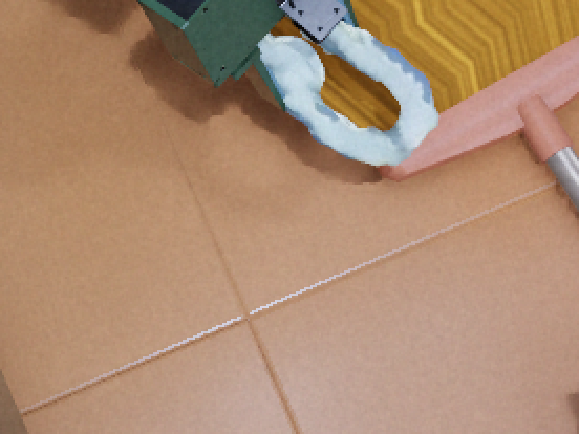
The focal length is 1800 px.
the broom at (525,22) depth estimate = 135 centimetres
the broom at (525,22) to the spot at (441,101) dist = 9 centimetres
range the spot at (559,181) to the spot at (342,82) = 17 centimetres
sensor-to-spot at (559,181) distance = 134 centimetres
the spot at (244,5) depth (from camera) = 111 centimetres
